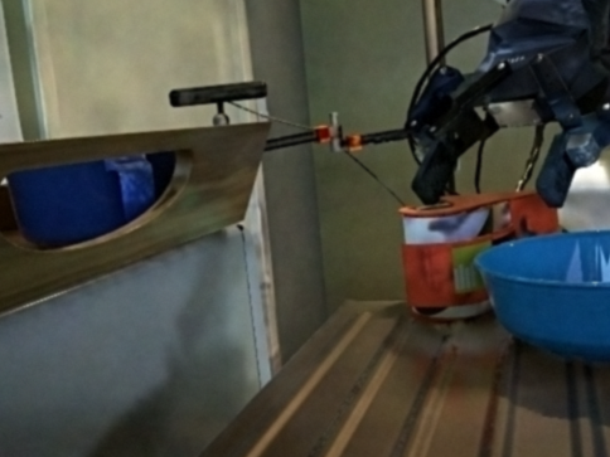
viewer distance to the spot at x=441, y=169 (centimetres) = 46.2
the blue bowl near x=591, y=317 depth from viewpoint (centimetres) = 29.8
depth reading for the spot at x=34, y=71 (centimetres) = 123.0
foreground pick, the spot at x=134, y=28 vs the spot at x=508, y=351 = spot at x=508, y=351
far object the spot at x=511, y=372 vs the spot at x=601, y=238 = spot at x=601, y=238
